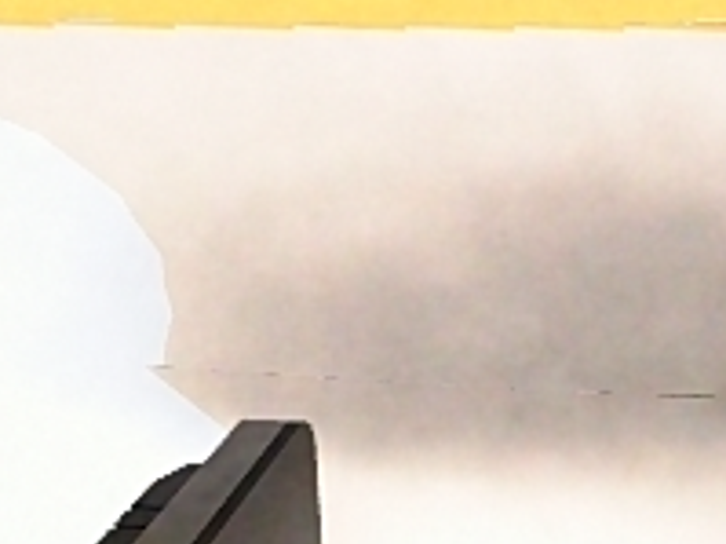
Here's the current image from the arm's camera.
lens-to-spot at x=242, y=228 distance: 17.6 cm.
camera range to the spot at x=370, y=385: 17.7 cm.
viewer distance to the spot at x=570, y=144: 16.0 cm.
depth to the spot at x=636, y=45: 15.4 cm.
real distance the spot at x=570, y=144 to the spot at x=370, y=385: 4.1 cm.
